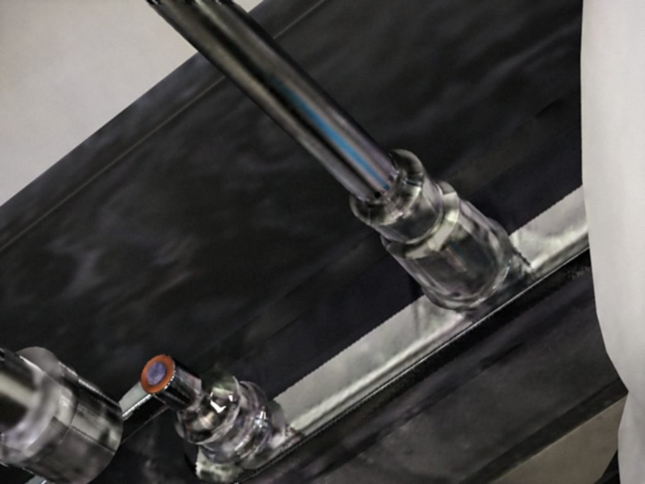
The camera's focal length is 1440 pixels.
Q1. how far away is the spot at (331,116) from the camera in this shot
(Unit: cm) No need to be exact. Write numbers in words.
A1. forty-two centimetres

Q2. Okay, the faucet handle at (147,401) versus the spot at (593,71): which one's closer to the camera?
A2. the spot at (593,71)

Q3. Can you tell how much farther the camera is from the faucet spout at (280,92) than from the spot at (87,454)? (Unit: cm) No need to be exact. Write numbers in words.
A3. twelve centimetres

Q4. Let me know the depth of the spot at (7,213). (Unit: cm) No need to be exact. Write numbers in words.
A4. fifty-one centimetres

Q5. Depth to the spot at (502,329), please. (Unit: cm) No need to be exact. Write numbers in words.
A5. forty-eight centimetres

